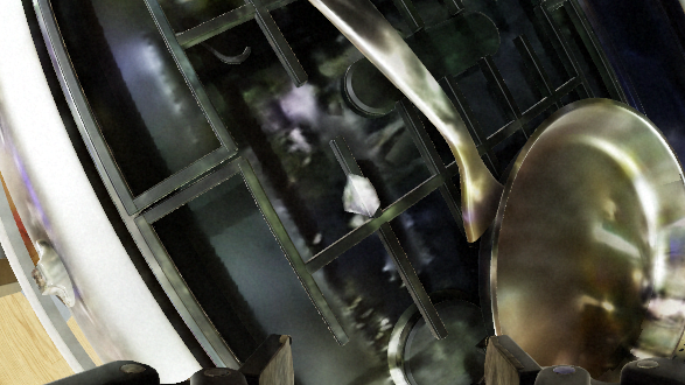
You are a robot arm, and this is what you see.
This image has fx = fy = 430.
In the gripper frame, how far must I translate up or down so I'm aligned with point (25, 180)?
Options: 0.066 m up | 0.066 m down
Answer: 0.066 m up
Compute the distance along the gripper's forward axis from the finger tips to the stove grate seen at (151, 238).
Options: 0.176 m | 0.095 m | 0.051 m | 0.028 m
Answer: 0.095 m
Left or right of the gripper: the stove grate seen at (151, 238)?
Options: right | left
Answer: left
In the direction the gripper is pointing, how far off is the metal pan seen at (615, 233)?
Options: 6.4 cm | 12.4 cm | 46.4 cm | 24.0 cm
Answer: 24.0 cm
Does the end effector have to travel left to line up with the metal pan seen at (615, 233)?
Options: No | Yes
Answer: No
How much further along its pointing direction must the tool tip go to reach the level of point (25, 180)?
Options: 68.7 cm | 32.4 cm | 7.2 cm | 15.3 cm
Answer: 7.2 cm
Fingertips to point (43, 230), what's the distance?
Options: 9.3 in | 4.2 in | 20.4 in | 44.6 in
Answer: 9.3 in
